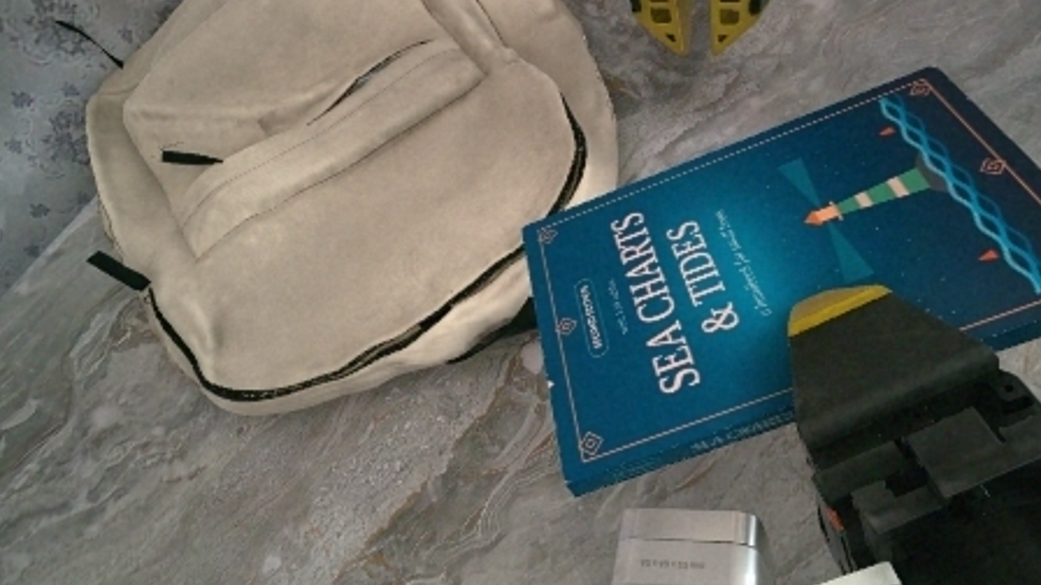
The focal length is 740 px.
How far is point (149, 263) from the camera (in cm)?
46.7
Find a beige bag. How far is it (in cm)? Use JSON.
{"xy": [328, 254], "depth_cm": 45.1}
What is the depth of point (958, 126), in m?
0.308
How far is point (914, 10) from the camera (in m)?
0.475
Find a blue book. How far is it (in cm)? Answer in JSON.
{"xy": [621, 321], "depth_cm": 30.1}
